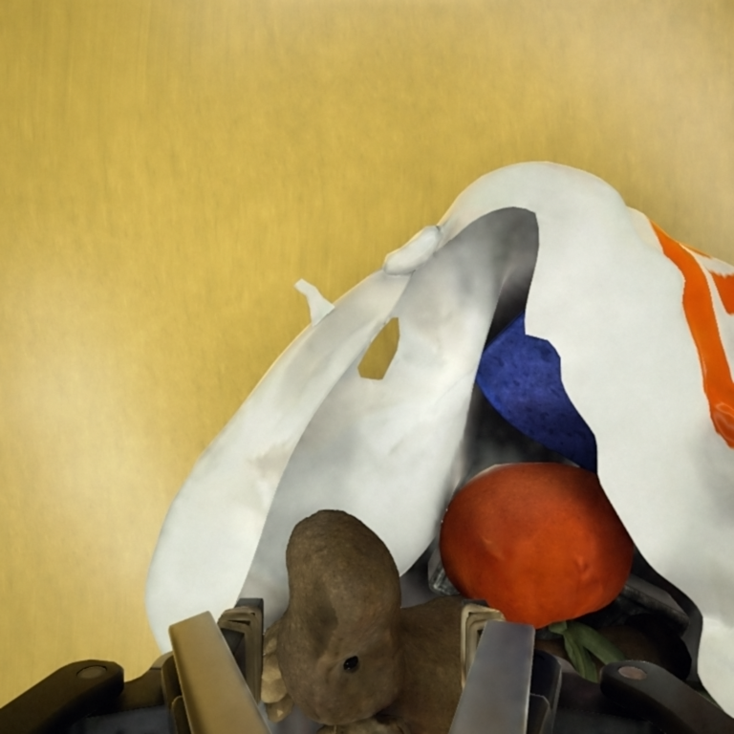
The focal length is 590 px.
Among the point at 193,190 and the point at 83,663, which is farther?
the point at 193,190

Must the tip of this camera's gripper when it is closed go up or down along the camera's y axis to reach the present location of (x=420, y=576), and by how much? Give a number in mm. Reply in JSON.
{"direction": "down", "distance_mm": 44}

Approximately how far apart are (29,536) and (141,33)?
30.1 centimetres

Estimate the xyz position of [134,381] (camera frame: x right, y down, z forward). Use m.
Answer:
(-0.136, 0.009, 0.343)

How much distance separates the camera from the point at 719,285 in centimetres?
24.5

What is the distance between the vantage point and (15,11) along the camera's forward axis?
0.329 m

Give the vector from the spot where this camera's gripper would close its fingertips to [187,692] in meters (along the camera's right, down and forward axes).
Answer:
(-0.027, -0.023, -0.074)

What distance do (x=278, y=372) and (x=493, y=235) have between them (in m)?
0.109

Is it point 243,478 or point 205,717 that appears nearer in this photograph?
point 205,717

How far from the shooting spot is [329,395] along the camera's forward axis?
0.800 ft

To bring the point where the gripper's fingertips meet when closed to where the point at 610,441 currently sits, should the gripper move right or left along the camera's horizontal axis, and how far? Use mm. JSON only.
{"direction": "right", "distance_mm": 89}

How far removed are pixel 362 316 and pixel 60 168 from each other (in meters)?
0.235

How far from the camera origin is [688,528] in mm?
205

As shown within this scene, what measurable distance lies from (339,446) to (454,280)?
86mm

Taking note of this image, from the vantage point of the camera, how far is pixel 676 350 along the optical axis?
0.710 ft

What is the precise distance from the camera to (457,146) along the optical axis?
315 mm

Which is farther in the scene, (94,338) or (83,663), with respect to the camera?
(94,338)

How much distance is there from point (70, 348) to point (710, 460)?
0.332 metres

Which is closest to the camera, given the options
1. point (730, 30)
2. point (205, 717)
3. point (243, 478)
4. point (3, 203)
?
point (205, 717)

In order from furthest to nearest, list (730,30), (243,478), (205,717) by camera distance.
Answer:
(730,30)
(243,478)
(205,717)

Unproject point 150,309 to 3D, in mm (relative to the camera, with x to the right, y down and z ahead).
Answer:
(-125, -33, 338)

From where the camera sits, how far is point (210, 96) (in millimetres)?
324

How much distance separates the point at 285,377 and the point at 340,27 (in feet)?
0.700

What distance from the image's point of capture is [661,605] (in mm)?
296

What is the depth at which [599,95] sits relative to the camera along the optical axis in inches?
12.06

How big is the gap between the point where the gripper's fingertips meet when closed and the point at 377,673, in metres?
0.041

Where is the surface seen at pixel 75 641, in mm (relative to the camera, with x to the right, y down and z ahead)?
(-180, 170, 362)
